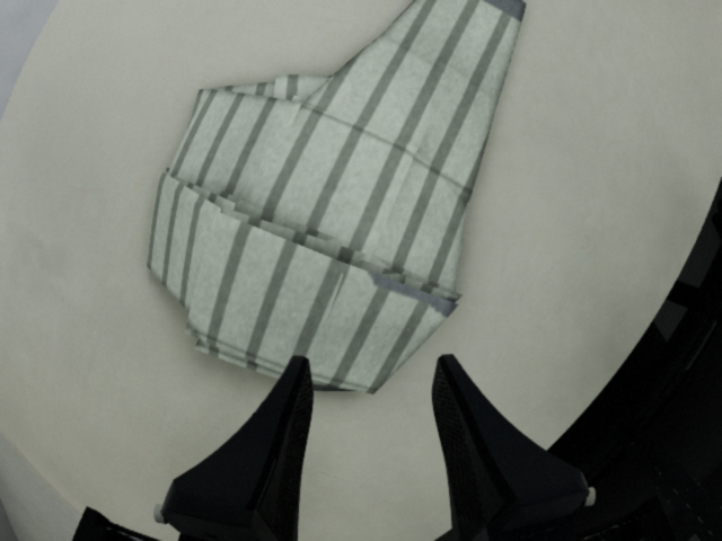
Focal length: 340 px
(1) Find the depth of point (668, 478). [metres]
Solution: Somewhere near 0.177 m.
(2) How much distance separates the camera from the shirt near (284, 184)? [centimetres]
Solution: Roughly 17.9 cm.
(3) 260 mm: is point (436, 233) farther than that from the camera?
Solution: No
